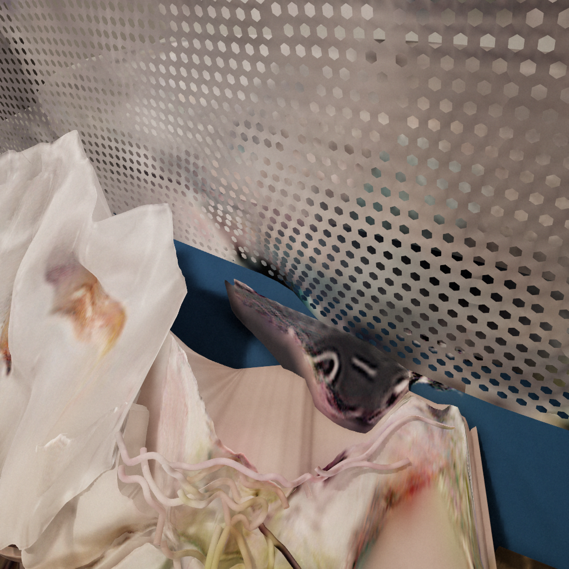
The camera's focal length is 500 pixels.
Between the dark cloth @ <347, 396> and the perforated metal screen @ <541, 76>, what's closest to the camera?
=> perforated metal screen
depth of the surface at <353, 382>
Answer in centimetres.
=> 33.0
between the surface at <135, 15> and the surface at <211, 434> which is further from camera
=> surface at <135, 15>
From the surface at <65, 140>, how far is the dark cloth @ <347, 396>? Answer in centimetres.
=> 29.1
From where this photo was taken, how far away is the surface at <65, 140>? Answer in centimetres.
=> 39.6
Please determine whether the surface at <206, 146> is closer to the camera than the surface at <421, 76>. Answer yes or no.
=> no
